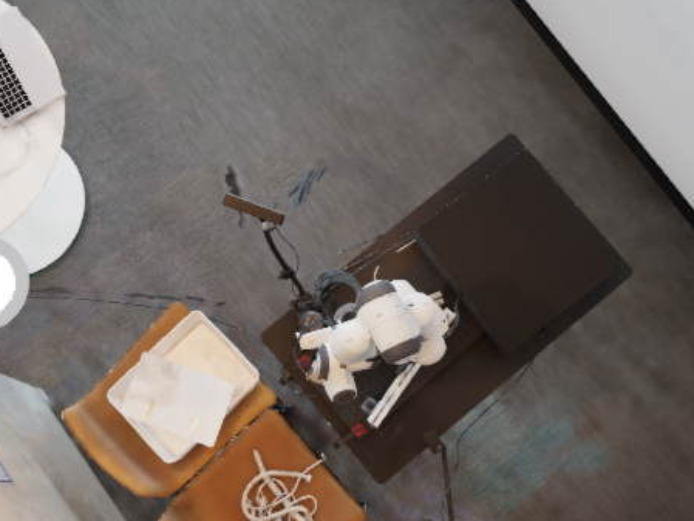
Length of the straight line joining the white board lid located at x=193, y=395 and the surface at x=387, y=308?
Looks like 0.81 metres.

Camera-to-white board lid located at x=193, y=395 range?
About 3.43 metres.

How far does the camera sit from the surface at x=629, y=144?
Approximately 4.55 metres.

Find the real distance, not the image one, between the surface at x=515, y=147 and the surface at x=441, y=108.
About 0.84 metres, straight-line.

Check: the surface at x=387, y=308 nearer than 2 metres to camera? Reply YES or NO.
NO

